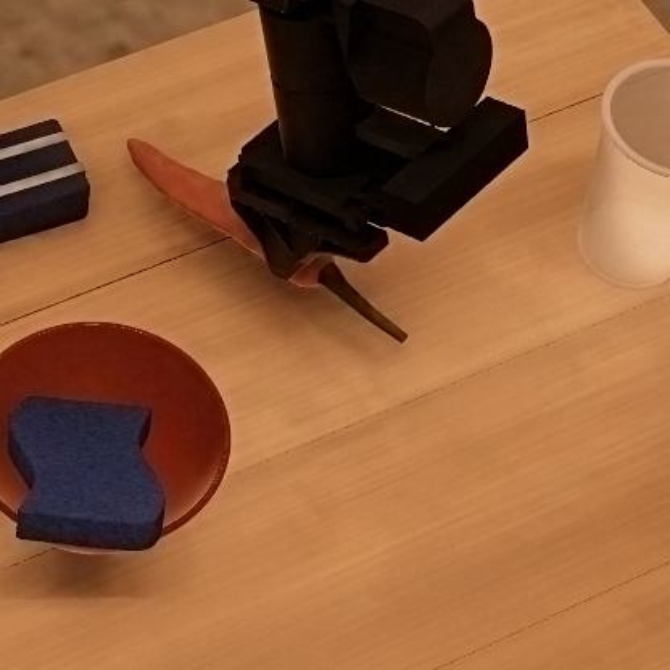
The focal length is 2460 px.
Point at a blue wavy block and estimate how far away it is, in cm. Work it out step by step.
Pixel: (71, 487)
Edges: (14, 466), (159, 481)
Apparent size = √((159 − 14)² + (481 − 466)²) = 146 px
Real size ≈ 8.0 cm
Depth = focal length × real size / apparent size = 2460 × 8.0 / 146 = 134.8 cm
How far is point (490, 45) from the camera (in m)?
1.25
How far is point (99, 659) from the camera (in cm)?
130.5
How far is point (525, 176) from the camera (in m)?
1.52
